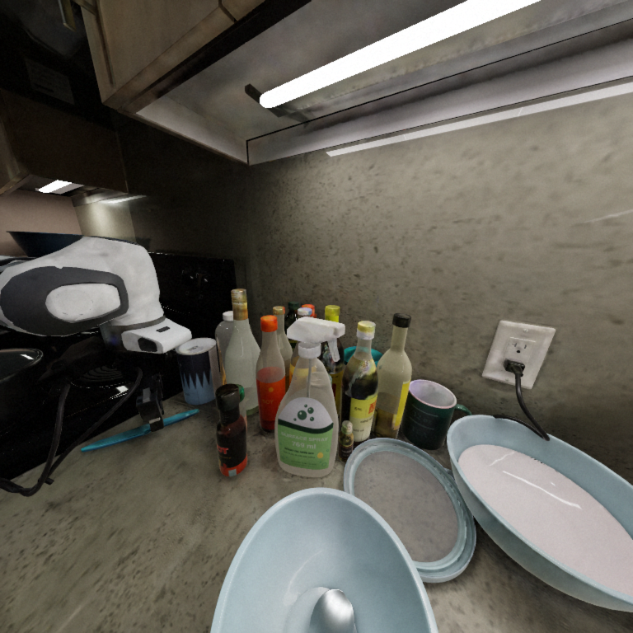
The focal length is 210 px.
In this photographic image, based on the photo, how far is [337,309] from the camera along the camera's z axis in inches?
16.29

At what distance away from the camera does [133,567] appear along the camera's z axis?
25.3 cm

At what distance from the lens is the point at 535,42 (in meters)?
0.277

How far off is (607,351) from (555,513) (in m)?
0.250

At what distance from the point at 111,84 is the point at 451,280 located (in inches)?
25.04

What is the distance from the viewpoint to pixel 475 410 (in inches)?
17.06

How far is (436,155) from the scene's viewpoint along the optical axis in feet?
1.211

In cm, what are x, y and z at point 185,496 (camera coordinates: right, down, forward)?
(-20.4, 27.9, 32.6)

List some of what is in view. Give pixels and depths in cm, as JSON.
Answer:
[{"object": "orange sauce bottle", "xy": [268, 390], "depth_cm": 40.1}, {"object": "blue bowl", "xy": [574, 466], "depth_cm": 31.8}, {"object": "clear spray bottle", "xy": [314, 438], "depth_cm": 33.0}]

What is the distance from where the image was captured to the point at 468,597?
24.1 cm

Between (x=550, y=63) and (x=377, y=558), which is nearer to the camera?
(x=377, y=558)

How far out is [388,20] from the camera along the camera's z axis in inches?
10.06

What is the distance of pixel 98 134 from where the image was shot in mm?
840

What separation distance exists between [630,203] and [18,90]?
60.68 inches

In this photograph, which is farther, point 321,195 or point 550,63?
point 321,195

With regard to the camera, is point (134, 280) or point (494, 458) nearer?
point (134, 280)

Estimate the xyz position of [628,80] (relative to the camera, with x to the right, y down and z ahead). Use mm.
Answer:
(382, -289, 258)

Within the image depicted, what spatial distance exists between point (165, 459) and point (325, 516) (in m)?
0.308
